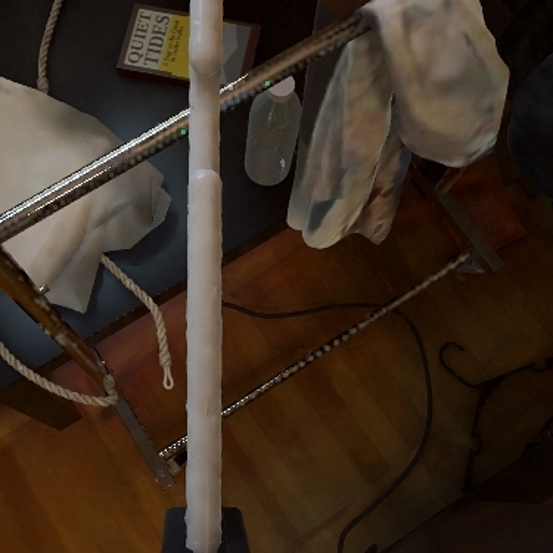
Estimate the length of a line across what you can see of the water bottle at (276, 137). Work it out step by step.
Real size ~ 5.7 cm
Opposite edges: (247, 134), (296, 140)
Apparent size = sqrt((296 - 247)**2 + (140 - 134)**2) = 49 px
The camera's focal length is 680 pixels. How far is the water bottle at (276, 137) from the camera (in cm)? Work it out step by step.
Distance = focal length * real size / apparent size = 680 * 5.7 / 49 = 79.1 cm
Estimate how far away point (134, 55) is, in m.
0.948
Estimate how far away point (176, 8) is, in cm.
98.7
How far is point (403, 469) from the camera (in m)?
1.267
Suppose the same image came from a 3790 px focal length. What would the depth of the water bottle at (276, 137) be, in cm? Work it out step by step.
Distance = focal length * real size / apparent size = 3790 * 5.7 / 49 = 440.9 cm
